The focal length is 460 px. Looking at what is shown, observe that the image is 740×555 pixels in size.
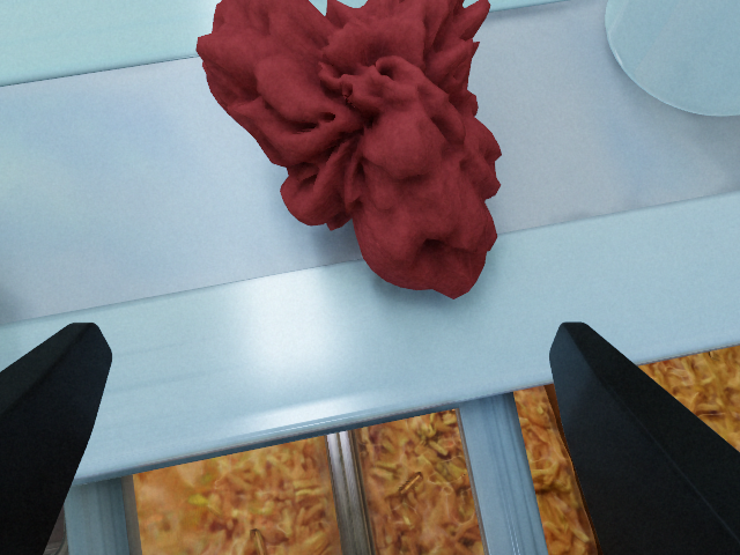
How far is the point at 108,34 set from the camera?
255 mm

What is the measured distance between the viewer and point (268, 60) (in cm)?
14.9

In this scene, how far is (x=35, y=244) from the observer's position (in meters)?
0.219

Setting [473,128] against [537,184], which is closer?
[473,128]

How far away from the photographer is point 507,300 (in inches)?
8.44

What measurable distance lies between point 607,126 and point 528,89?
4.5cm

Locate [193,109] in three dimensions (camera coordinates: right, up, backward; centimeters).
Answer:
(-9.2, 8.8, -24.1)

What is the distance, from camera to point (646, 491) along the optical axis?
0.208ft

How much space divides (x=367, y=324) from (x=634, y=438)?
0.492 ft

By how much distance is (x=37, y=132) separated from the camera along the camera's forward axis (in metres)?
0.236

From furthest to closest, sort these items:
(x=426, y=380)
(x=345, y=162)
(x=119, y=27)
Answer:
(x=119, y=27)
(x=426, y=380)
(x=345, y=162)

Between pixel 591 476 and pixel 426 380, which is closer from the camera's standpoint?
pixel 591 476

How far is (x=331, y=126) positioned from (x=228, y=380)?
0.389 feet

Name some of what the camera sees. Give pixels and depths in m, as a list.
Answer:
- red cloth (289, 74): 0.151 m

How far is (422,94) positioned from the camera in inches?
5.86

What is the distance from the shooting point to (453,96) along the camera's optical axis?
0.555 ft

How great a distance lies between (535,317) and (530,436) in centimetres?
50.7

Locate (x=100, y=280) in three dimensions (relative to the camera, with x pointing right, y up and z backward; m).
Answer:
(-0.126, -0.001, -0.215)
